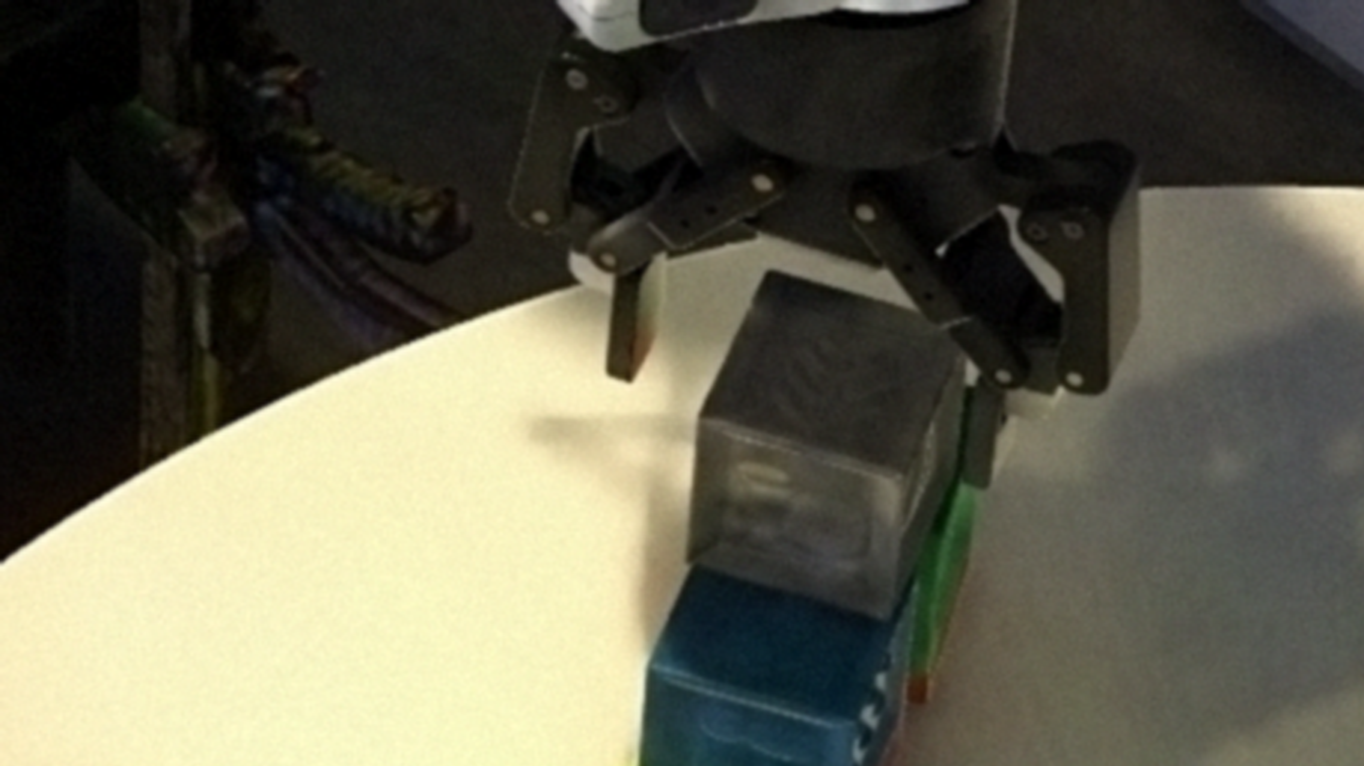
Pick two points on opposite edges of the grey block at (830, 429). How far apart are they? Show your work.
True span ~ 7.5 cm
Edge pixels: (784, 590), (868, 297)
Span in pixels = sqrt((868 - 784)**2 + (590 - 297)**2) = 305 px
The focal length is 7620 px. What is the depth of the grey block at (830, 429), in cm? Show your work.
Distance from the camera = focal length * true span / span in pixels = 7620 * 7.5 / 305 = 187.4 cm
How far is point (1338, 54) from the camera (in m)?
3.236
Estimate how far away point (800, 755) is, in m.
1.867
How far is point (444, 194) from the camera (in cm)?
211.7
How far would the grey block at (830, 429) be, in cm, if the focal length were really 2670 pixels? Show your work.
Distance from the camera = focal length * true span / span in pixels = 2670 * 7.5 / 305 = 65.7 cm
